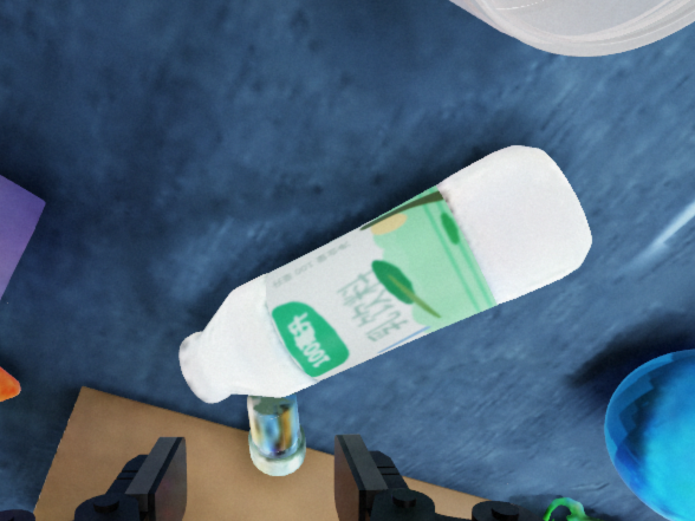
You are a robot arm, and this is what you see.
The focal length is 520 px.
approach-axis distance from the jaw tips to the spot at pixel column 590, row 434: 8 centimeters
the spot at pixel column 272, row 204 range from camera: 15 centimeters
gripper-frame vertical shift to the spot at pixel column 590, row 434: Down 2 centimeters
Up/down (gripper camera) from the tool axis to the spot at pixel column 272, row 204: Up
